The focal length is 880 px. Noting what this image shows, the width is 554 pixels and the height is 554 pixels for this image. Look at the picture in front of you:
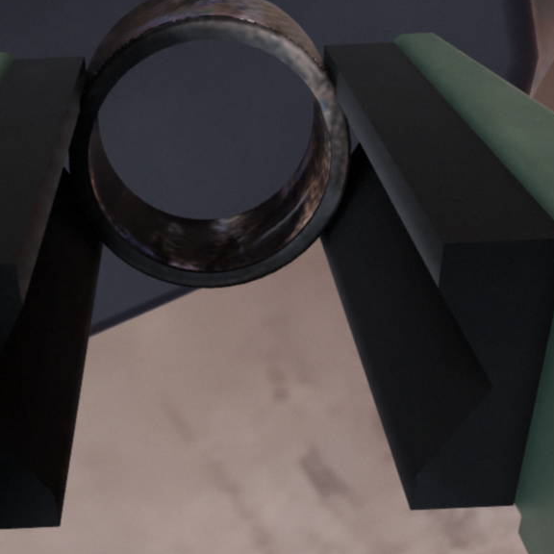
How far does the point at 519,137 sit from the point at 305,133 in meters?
0.17

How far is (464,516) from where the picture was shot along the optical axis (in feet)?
1.98

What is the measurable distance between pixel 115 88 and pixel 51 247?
0.15 meters

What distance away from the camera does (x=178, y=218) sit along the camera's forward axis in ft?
0.36

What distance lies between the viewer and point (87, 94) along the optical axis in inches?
3.44

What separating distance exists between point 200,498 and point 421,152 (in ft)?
1.76

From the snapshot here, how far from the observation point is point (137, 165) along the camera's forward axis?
9.25 inches

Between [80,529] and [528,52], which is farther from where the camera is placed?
[80,529]

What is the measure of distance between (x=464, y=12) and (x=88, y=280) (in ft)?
0.54

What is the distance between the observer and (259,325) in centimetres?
51.9

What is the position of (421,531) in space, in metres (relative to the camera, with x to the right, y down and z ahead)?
(0.100, 0.178, 0.607)

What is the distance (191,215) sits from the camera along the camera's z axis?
24.3 cm

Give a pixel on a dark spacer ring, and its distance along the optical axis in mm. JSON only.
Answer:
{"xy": [190, 15], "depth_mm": 86}

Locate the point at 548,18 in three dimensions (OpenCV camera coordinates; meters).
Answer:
(0.077, -0.073, 0.269)

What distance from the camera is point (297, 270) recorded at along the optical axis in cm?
50.5

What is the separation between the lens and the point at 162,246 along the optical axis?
0.10 meters

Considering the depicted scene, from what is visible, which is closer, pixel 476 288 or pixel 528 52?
pixel 476 288
